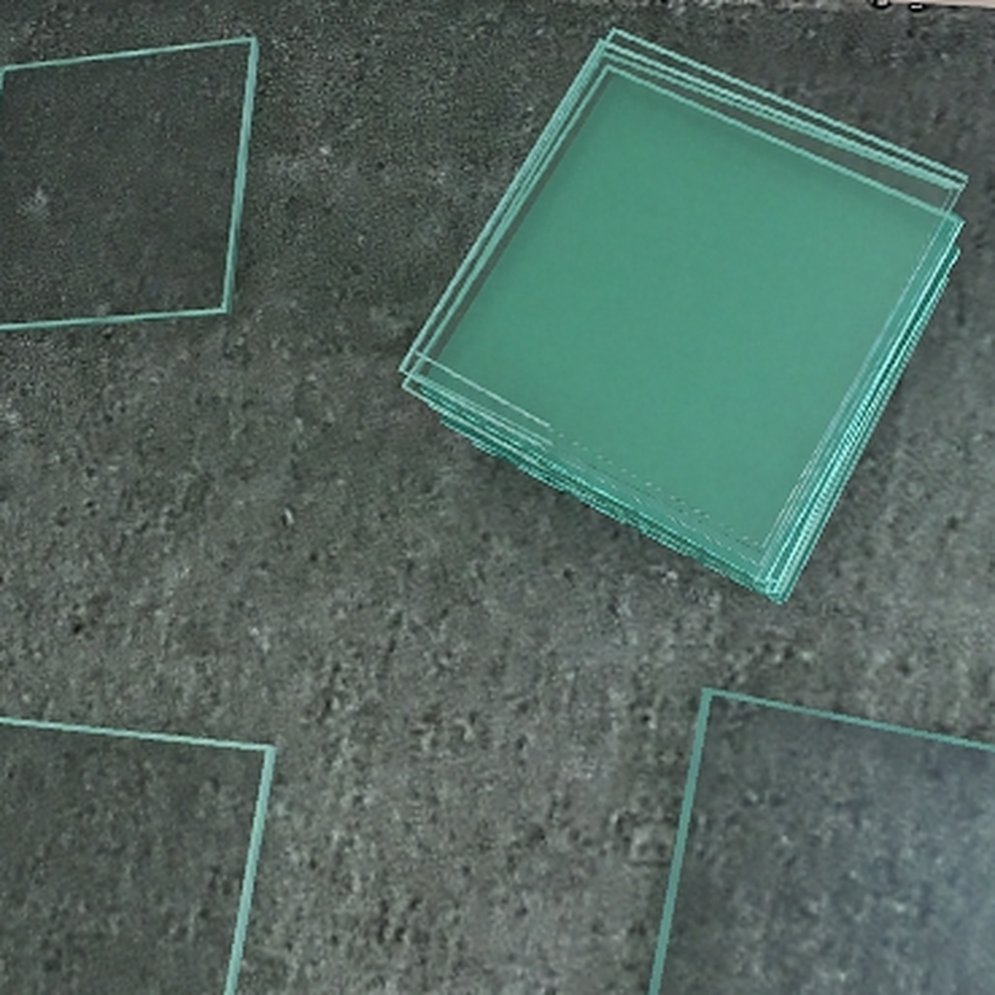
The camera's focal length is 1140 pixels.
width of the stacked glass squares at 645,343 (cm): 10.0
